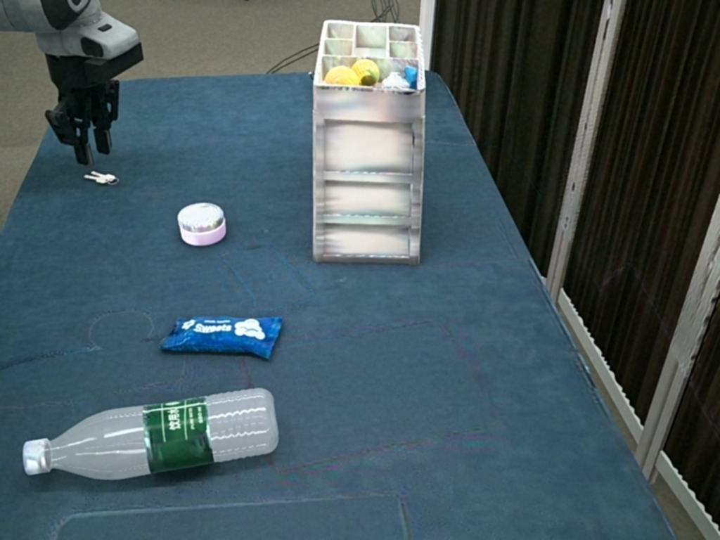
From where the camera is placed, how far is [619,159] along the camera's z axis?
163.5 cm

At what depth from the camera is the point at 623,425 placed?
5.749 feet

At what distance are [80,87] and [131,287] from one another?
29.3cm

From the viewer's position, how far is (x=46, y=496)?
2.389 ft

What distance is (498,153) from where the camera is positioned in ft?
6.390

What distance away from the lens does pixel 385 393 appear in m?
0.837

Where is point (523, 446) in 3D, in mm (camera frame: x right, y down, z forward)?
(161, 174, 780)

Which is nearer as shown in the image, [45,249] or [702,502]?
[45,249]

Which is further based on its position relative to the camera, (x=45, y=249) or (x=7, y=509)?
(x=45, y=249)

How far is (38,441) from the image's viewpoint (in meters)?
0.718

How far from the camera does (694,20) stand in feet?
4.336

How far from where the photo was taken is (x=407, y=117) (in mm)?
894

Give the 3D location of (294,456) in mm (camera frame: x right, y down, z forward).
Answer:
(-64, 181, 767)

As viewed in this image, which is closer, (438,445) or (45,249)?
(438,445)

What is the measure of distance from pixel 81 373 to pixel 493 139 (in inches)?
51.84

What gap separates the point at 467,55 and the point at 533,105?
0.664ft

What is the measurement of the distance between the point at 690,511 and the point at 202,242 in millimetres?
1051
